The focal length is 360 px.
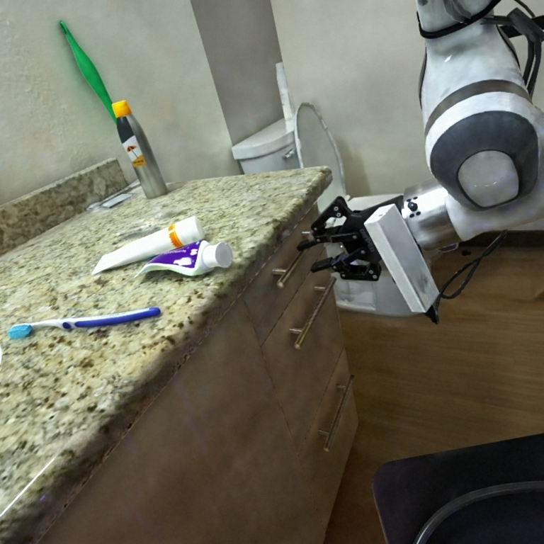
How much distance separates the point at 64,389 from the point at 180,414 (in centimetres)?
12.5

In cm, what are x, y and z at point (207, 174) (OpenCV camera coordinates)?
(-22.3, -33.5, 124.2)

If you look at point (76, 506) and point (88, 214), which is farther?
point (88, 214)

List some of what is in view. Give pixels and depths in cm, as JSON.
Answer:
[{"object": "toothbrush", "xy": [131, 316], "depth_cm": 37.2}, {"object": "silver bottle", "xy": [136, 146], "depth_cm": 72.8}, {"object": "drawer", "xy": [309, 326], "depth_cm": 61.3}]

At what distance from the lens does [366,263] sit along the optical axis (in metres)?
1.41

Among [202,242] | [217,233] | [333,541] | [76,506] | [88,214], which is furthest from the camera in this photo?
[333,541]

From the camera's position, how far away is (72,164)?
82.9cm

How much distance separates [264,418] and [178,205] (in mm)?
415

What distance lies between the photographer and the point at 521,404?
3.475 ft

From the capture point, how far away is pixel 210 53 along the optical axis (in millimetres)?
1229

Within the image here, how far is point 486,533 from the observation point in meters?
0.25

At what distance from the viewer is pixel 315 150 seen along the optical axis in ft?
4.59

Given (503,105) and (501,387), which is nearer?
(503,105)

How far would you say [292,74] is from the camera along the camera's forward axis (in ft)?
5.55

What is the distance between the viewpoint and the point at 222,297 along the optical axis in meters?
0.40

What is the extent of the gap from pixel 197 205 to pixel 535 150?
0.51 meters

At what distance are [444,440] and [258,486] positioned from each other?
2.346 feet

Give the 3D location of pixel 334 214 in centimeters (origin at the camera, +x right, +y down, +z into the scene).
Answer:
(8.7, -8.0, 50.3)
